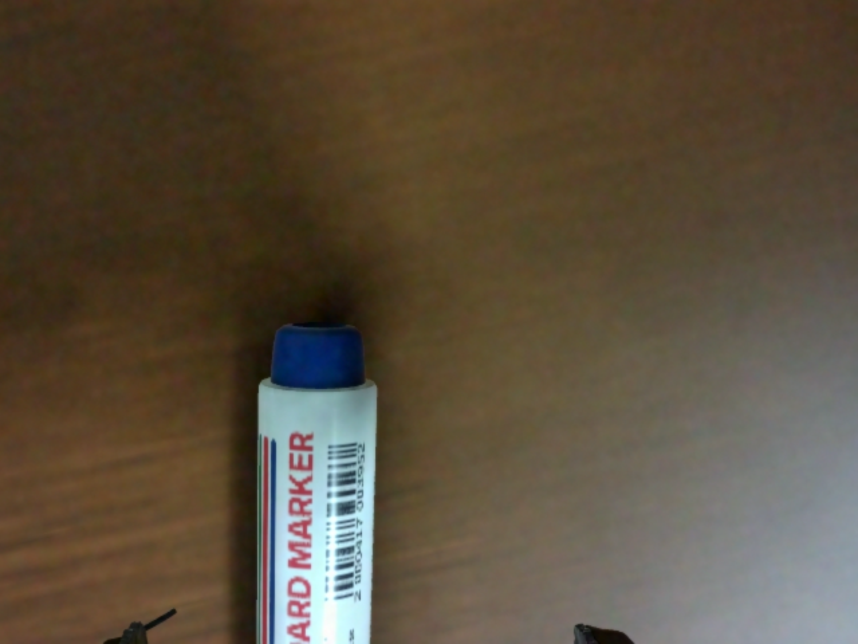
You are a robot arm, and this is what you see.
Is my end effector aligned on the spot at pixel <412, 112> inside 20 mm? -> Nope
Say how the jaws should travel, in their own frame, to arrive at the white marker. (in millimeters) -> Left: 5 mm, up: 4 mm, forward: 34 mm
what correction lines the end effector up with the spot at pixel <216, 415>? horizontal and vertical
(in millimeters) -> Left: 24 mm, up: 3 mm
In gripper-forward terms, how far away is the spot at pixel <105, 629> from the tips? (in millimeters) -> 39 mm
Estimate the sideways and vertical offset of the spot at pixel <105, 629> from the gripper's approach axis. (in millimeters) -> Left: 41 mm, down: 27 mm
